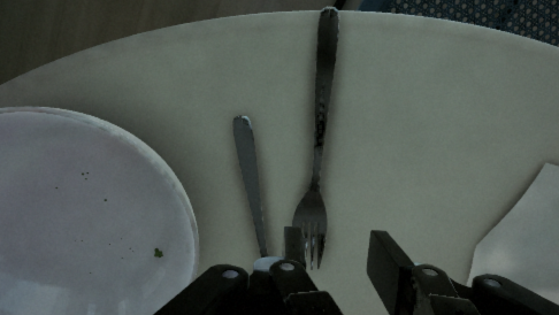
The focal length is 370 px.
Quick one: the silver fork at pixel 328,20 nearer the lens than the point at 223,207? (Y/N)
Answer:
Y.
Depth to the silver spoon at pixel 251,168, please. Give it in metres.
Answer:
Approx. 0.271 m.
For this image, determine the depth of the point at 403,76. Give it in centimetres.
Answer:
Approx. 25.2 cm.
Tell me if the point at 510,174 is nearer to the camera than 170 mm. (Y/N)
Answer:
N.
